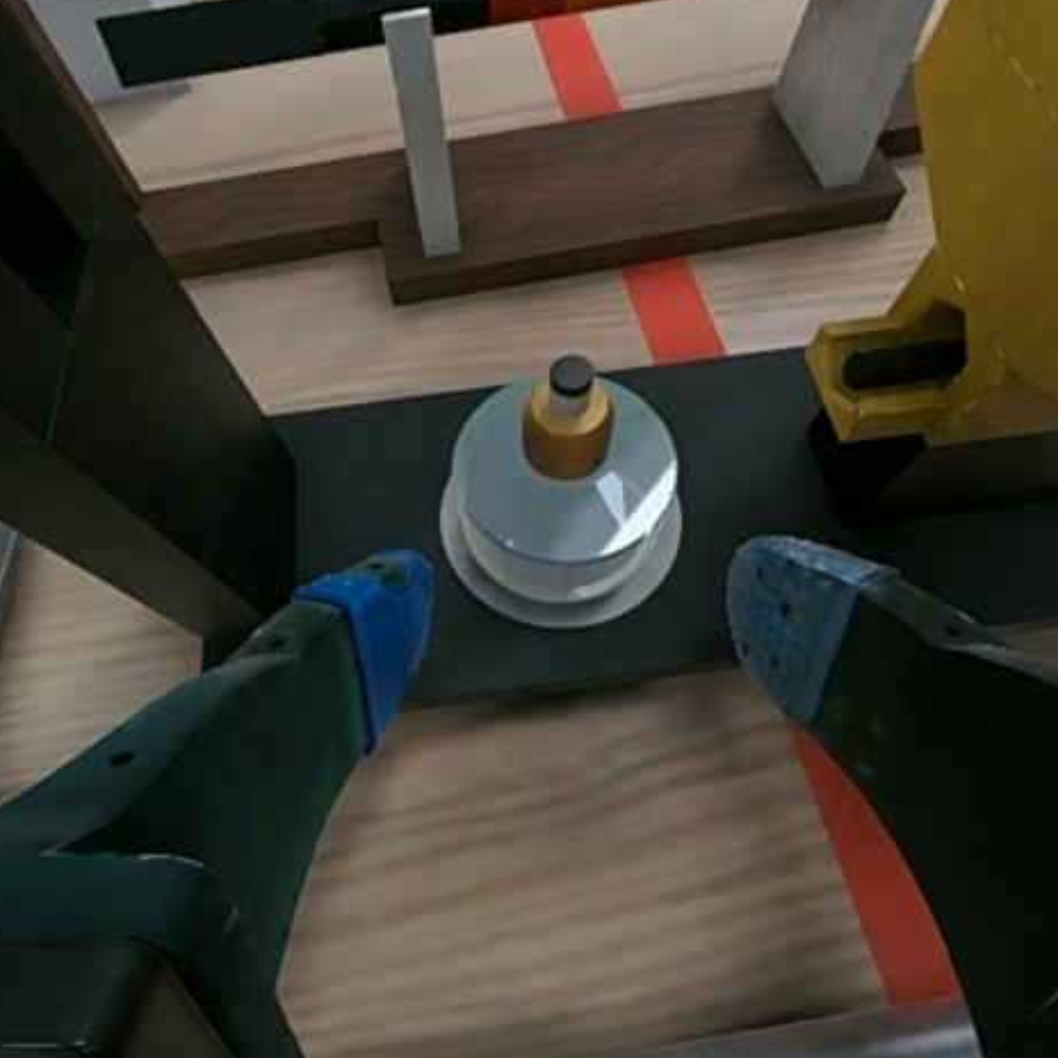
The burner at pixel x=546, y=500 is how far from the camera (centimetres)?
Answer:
11.2 centimetres
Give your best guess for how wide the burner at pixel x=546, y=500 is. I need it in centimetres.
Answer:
4.6 centimetres
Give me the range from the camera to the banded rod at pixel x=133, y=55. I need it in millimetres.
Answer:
136 millimetres
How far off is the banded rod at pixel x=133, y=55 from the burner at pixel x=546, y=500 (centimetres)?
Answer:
13.4 centimetres
